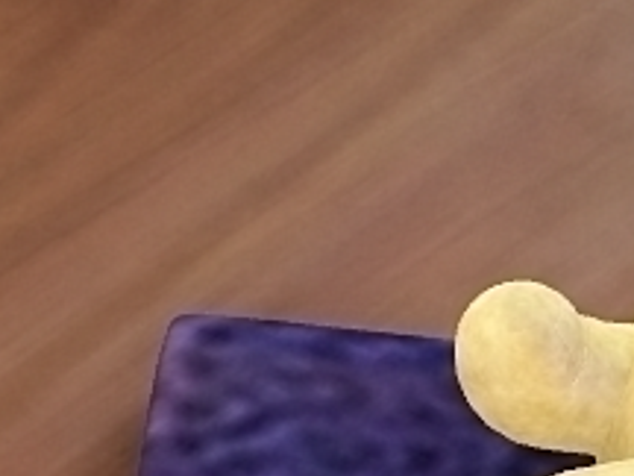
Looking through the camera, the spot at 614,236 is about 68.4 centimeters away.
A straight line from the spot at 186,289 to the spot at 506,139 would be 3.9 centimeters long.
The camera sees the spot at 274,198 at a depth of 69.0 centimeters.
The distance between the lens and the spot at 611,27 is 71.5 centimeters.
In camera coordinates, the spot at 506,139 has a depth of 69.8 centimeters.
